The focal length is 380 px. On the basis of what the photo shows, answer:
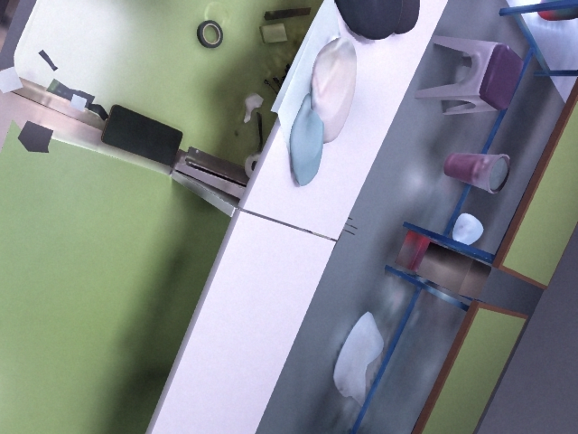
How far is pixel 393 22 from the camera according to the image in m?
0.641

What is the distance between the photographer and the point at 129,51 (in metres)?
0.787

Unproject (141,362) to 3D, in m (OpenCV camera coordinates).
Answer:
(-0.401, 0.393, 1.018)

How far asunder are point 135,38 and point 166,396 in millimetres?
709

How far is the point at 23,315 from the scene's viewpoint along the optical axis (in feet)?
2.683

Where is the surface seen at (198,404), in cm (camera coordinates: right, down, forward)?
(-17.2, 35.4, 70.9)

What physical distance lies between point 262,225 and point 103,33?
0.508 m

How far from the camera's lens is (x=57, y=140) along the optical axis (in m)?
0.759

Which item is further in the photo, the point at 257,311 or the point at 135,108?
the point at 135,108

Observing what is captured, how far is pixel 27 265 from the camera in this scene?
794 mm

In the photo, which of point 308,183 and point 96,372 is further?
point 96,372

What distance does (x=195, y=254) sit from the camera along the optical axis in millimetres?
1018

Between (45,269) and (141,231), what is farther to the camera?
(141,231)

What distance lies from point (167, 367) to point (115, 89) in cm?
75.4

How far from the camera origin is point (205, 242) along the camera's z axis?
1.025 meters

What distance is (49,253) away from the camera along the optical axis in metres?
0.811
